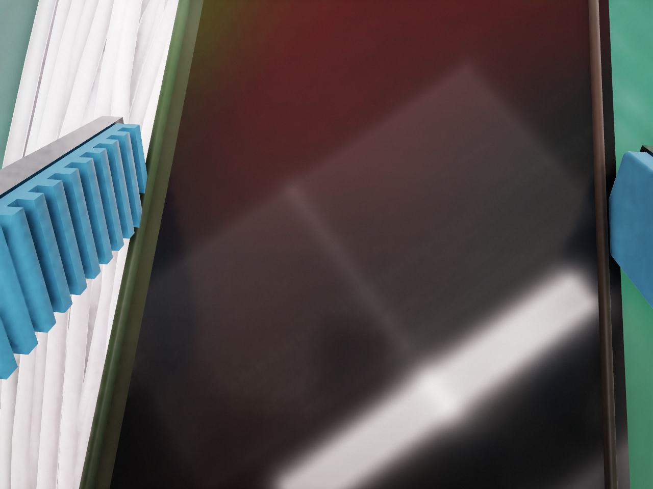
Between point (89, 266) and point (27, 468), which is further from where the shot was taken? Point (27, 468).
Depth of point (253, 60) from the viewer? About 0.093 metres.
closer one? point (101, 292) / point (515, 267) Point (515, 267).
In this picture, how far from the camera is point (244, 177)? About 0.089 metres.
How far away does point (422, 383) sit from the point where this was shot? About 0.081 metres.
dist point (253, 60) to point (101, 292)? About 0.059 metres.
